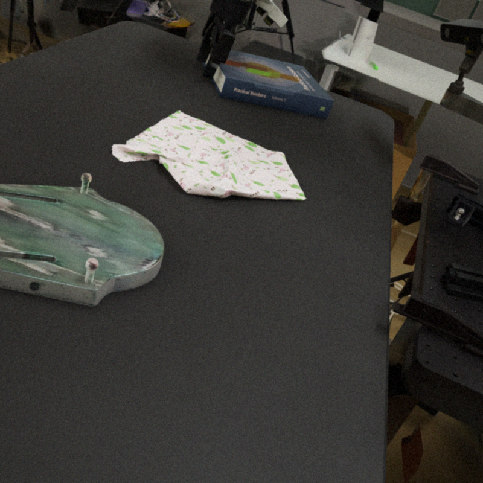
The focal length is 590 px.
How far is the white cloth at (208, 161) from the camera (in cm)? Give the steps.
Real size ≈ 27.0 cm
Endpoints: (139, 134), (302, 200)
Apparent size = √((302 - 139)² + (200 - 134)²) = 176 px
Depth = focal length × real size / apparent size = 590 × 27.0 / 176 = 90.5 cm
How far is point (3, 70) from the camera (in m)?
0.97
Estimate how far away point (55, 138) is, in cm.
82.1
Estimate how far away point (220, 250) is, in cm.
69.8
